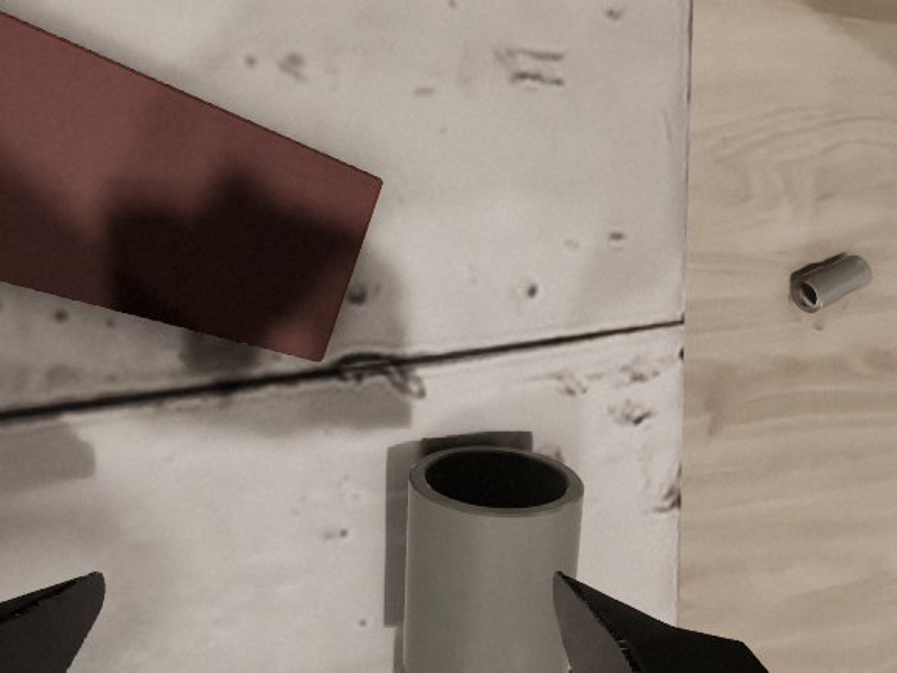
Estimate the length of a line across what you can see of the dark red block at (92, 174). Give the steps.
True size ~ 3.9 cm
Edge pixels: (61, 297), (121, 63)
Size in pixels = sqrt((121 - 61)**2 + (297 - 63)**2) = 242 px
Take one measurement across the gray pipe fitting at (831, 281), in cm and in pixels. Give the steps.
True size ~ 4.7 cm
Edge pixels: (794, 300), (868, 263)
Size in pixels = sqrt((868 - 794)**2 + (300 - 263)**2) = 83 px
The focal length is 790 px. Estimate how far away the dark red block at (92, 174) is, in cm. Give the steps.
Depth = focal length * true size / size in pixels = 790 * 3.9 / 242 = 12.7 cm
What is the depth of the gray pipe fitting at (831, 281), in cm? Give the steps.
Depth = focal length * true size / size in pixels = 790 * 4.7 / 83 = 44.7 cm
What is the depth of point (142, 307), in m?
0.135
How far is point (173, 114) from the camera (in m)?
0.130
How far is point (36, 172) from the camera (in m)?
0.125
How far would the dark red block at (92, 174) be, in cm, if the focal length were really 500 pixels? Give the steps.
Depth = focal length * true size / size in pixels = 500 * 3.9 / 242 = 8.1 cm
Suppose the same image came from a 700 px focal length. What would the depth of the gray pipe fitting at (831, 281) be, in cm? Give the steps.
Depth = focal length * true size / size in pixels = 700 * 4.7 / 83 = 39.6 cm
